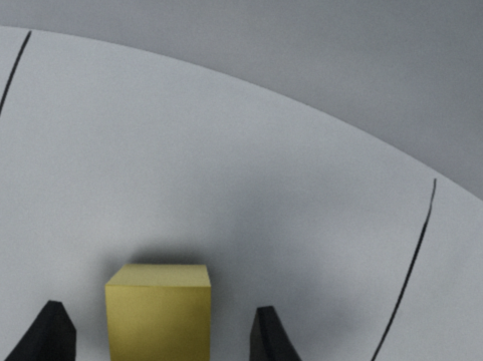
Centering the tool tip on the point at <347, 320> calls for a sideways translation of 0.10 m right.
Depth-wise, along the approach, the point at <347, 320> lies in front of the fingers by 0.02 m.
